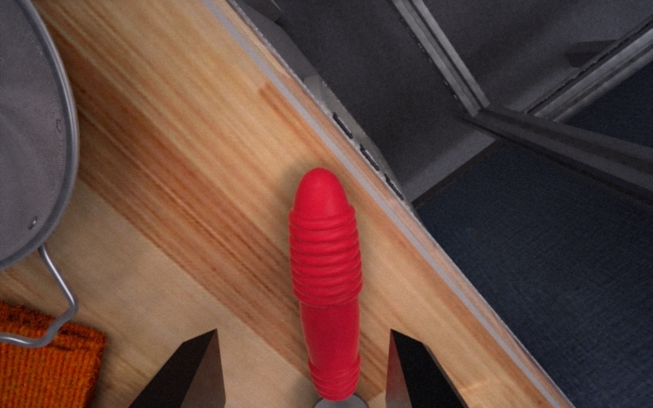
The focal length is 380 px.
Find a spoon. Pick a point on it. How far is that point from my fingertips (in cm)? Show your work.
Where the fingertips would meet: at (303, 373), depth ~ 9.8 cm
Spoon: at (329, 236), depth ~ 10.9 cm
Ahead = object depth - fingertip depth = 10.9 - 9.8 = 1.1 cm
Right of the fingertips ~ 0.7 cm
Down from the fingertips ~ -3.5 cm
Straight-line distance = sqrt(ahead**2 + right**2 + down**2) = sqrt(1.1**2 + 0.7**2 + (-3.5)**2) = 3.7 cm
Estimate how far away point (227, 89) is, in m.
0.114
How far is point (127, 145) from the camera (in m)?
0.120
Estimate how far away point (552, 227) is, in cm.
44.7
